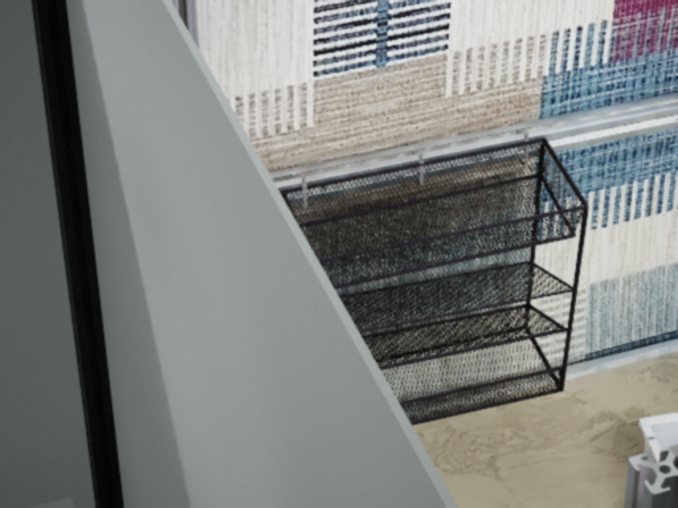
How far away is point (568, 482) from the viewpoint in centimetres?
233.0

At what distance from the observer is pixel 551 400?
2.44 m

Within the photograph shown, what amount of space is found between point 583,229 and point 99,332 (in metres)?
0.55

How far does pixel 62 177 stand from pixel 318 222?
0.31m

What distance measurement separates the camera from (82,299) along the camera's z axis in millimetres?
2133

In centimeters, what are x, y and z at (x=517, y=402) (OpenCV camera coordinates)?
(22.2, 18.6, 244.0)

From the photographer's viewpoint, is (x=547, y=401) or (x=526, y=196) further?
(x=547, y=401)

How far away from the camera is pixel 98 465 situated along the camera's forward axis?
90.00 inches

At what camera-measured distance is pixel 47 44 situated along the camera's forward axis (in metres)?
1.93

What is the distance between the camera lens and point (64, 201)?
6.716 feet

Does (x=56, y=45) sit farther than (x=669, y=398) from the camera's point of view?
No

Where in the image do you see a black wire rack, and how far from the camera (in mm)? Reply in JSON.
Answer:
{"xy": [498, 312], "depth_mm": 2374}

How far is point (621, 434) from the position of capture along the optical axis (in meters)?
2.39

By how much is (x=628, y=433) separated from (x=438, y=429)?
231 mm

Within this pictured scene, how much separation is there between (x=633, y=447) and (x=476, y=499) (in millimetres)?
213

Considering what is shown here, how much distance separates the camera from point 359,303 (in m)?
2.25

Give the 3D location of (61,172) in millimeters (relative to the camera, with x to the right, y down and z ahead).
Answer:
(-287, -84, 2024)

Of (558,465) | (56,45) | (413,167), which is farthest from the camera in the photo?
(558,465)
